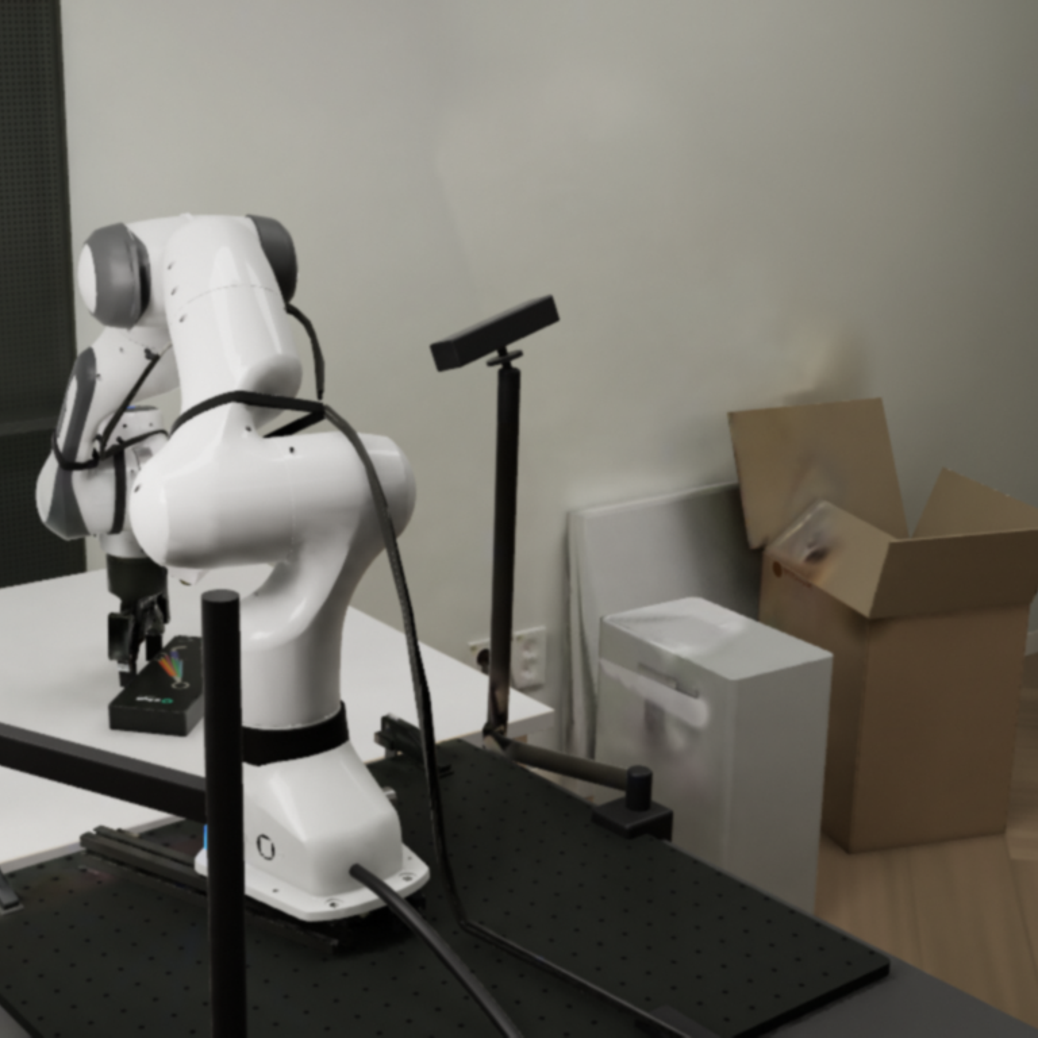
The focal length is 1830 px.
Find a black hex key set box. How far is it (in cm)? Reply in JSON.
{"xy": [176, 706], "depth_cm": 216.0}
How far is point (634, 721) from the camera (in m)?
3.17
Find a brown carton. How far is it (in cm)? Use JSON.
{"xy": [912, 599], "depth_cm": 332.1}
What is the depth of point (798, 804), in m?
3.08
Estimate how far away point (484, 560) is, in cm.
350.3
